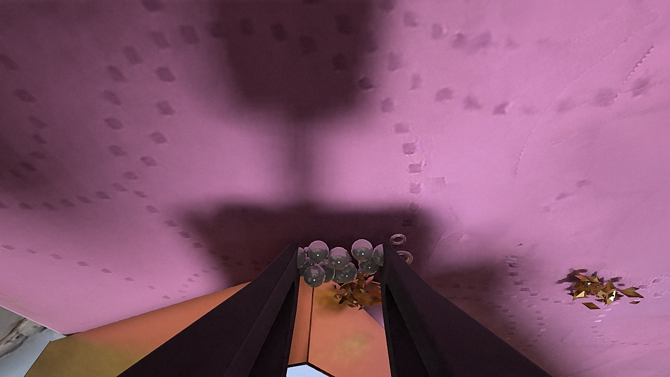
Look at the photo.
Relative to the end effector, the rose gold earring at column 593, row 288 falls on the right.
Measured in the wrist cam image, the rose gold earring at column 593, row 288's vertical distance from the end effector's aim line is 0.024 metres down.
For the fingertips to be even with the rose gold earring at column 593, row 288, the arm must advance 0.006 metres.
